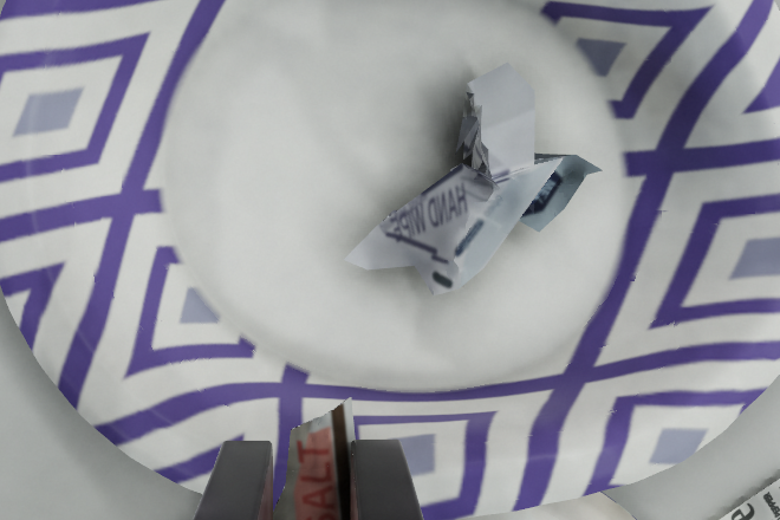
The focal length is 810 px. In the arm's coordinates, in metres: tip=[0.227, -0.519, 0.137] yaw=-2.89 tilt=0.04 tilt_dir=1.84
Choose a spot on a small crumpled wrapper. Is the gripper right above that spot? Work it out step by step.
Small crumpled wrapper: pixel (417, 236)
Where the gripper would land: (317, 389)
Offset right in the picture ≈ 0.021 m
Offset up in the picture ≈ 0.034 m
Picture right, in the arm's axes = (cos(yaw), sin(yaw)) = (cos(-2.89), sin(-2.89)) = (-0.969, -0.249)
Picture up, in the arm's axes = (-sin(yaw), cos(yaw)) = (0.249, -0.969)
Move = offset right · picture right + offset up · picture up = 0.021 · (-0.969, -0.249) + 0.034 · (0.249, -0.969) = (-0.012, -0.038) m
Target = tip + move = (0.227, -0.519) + (-0.012, -0.038) = (0.215, -0.557) m
Length of the move = √((-0.012)² + (-0.038)²) = 0.040 m
Lined up (within 0.02 m)? 0.040 ≥ 0.02, so no
